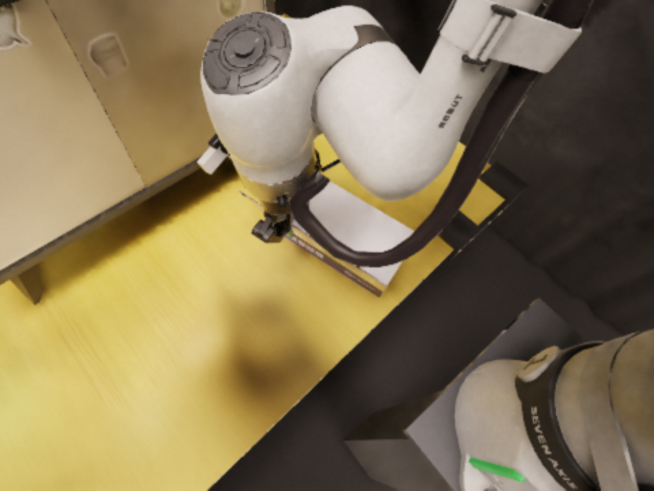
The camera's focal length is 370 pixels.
In the depth comparison of pixel (215, 291) and pixel (180, 59), the closer one is pixel (180, 59).
The depth at pixel (277, 351) is 63.7 cm.
From where the picture was taken, pixel (596, 322) is about 154.9 cm away.
In this image, the depth of pixel (545, 161) is roughly 134.0 cm.
Along the camera's viewing axis, pixel (650, 161) is 110.2 cm out.
Seen from the camera, pixel (61, 124) lies at a depth of 43.2 cm.
